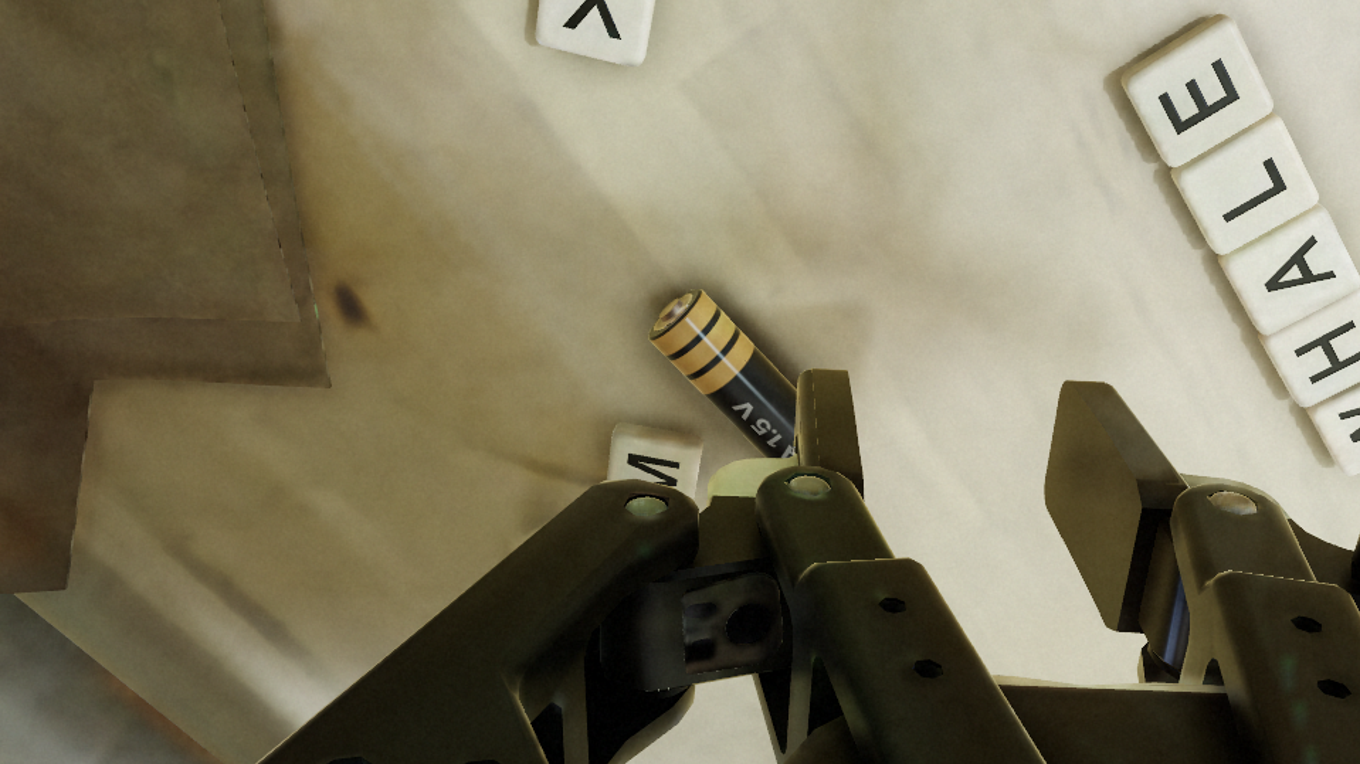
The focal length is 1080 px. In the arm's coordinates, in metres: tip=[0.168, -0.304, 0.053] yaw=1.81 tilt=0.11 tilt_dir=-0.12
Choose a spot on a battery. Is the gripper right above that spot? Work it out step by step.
Battery: pixel (726, 359)
Where the gripper would land: (920, 307)
Gap right in the image ≈ -0.038 m
Gap up in the image ≈ -0.007 m
Image right, in the arm's axes = (cos(yaw), sin(yaw)) = (cos(1.81), sin(1.81)) = (-0.237, 0.972)
Image up, in the arm's axes = (-sin(yaw), cos(yaw)) = (-0.972, -0.237)
Move = gap right · image right + gap up · image up = -0.038 · (-0.237, 0.972) + (-0.007) · (-0.972, -0.237) = (0.016, -0.035) m
Target = tip + move = (0.168, -0.304) + (0.016, -0.035) = (0.184, -0.339) m
Length of the move = √(0.016² + (-0.035)²) = 0.038 m
Lined up (within 0.02 m)? 0.038 ≥ 0.02, so no
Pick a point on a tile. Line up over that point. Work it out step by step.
Tile: pixel (1267, 272)
Where the gripper would land: (920, 307)
Gap right in the image ≈ 0.061 m
Gap up in the image ≈ 0.013 m
Image right, in the arm's axes = (cos(yaw), sin(yaw)) = (cos(1.81), sin(1.81)) = (-0.237, 0.972)
Image up, in the arm's axes = (-sin(yaw), cos(yaw)) = (-0.972, -0.237)
Move = gap right · image right + gap up · image up = 0.061 · (-0.237, 0.972) + 0.013 · (-0.972, -0.237) = (-0.027, 0.056) m
Target = tip + move = (0.168, -0.304) + (-0.027, 0.056) = (0.141, -0.248) m
Length of the move = √((-0.027)² + 0.056²) = 0.062 m
Lined up to begin with (within 0.02 m)? 0.062 ≥ 0.02, so no
